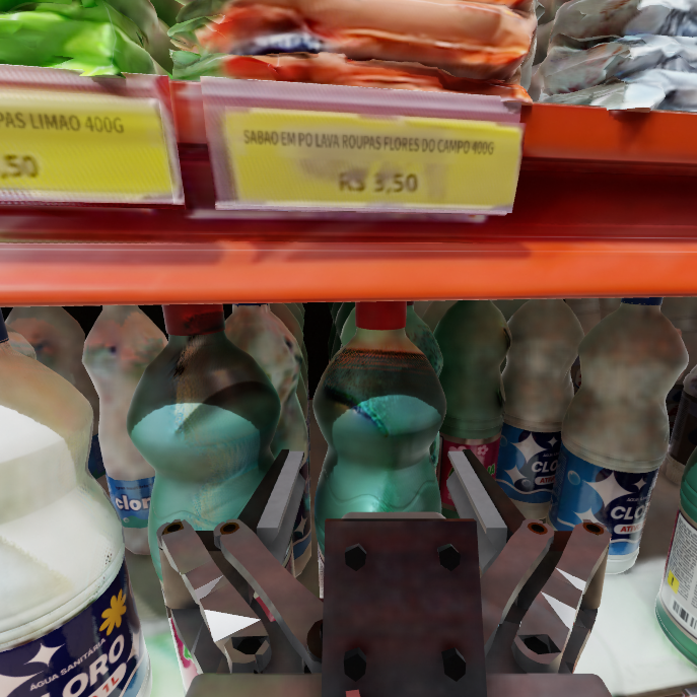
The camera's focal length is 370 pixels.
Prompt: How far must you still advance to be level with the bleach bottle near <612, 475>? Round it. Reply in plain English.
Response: About 9 centimeters.

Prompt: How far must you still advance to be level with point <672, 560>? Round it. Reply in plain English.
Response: About 5 centimeters.

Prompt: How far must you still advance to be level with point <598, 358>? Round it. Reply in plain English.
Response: About 10 centimeters.

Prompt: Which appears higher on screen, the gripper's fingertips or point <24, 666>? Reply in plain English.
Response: In the camera image, the gripper's fingertips appear higher than point <24, 666>.

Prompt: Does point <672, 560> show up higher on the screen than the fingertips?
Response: No.

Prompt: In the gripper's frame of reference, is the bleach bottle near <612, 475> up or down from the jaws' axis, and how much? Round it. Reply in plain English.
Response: Go 6 centimeters down.

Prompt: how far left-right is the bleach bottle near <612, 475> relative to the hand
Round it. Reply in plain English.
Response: Estimate: 20 centimeters right.

